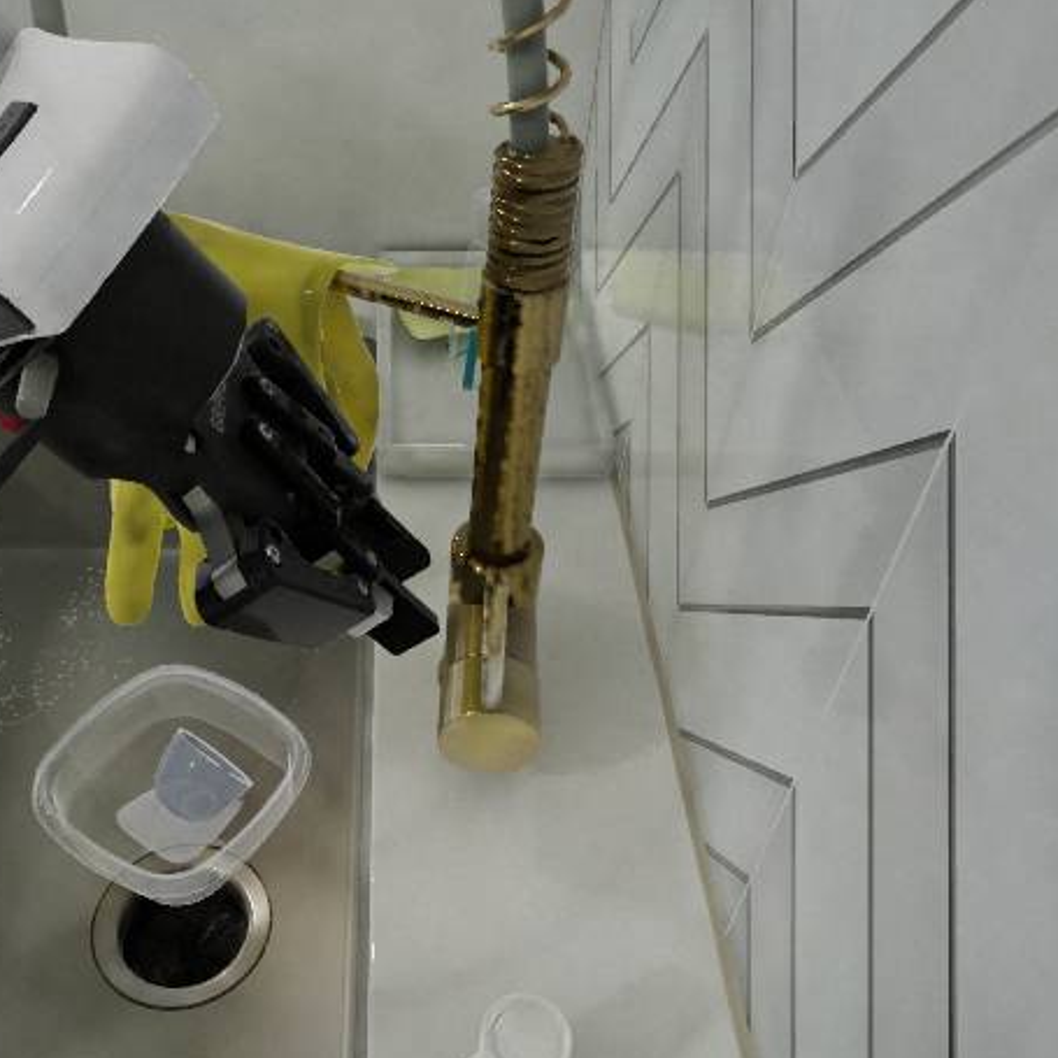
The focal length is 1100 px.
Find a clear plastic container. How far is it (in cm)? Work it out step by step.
Position in the image: (168, 691)
Opposite edges: (88, 864), (257, 695)
Size in pixels = √((257 − 88)² + (864 − 695)²) = 239 px
Physical size ≈ 16.6 cm
Distance = focal length × physical size ÷ size in pixels = 1100 × 16.6 ÷ 239 = 76.4 cm
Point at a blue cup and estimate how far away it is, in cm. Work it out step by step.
Position in the image: (198, 791)
Opposite edges: (162, 757), (227, 809)
Size in pixels = √((227 − 162)² + (809 − 757)²) = 83 px
Physical size ≈ 5.7 cm
Distance = focal length × physical size ÷ size in pixels = 1100 × 5.7 ÷ 83 = 75.5 cm
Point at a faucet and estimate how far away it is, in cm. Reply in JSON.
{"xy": [515, 254], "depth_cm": 37.8}
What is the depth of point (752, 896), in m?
0.419
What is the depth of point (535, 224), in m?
0.368
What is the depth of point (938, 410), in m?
0.280
